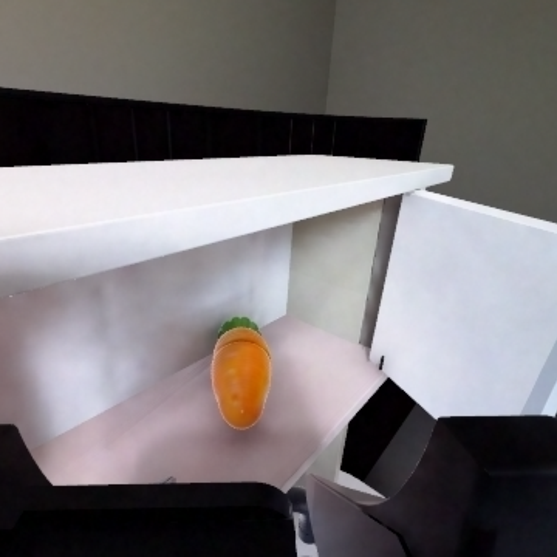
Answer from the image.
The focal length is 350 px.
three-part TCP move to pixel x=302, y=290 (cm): 5.0 right / 2.4 up / 16.6 forward
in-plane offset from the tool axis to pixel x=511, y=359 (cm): 12.4 right / 4.3 up
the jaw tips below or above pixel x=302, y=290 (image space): below
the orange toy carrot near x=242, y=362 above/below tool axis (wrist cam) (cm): 2.4 up
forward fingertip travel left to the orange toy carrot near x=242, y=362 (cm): 5.5
